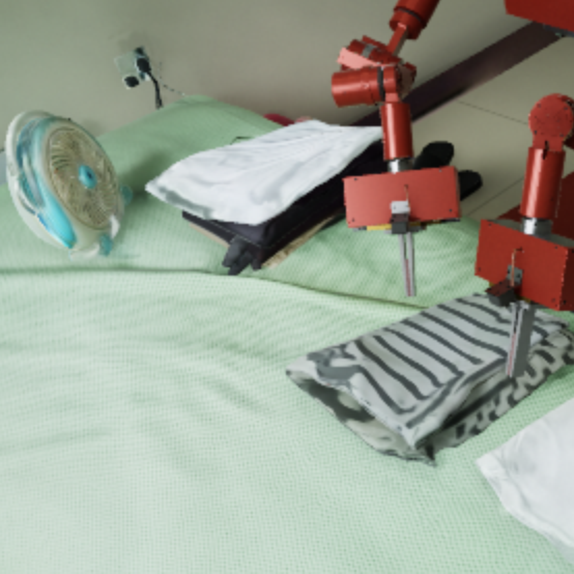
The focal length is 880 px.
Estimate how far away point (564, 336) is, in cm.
116.8
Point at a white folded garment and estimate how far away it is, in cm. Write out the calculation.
Position in the image: (222, 185)
Opposite edges: (171, 205), (368, 146)
Size in pixels = √((368 − 171)² + (205 − 146)²) = 206 px
Actual size ≈ 35.2 cm
Depth = focal length × actual size ÷ size in pixels = 880 × 35.2 ÷ 206 = 150.4 cm
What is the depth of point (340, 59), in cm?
151.0
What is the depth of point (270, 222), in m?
1.445
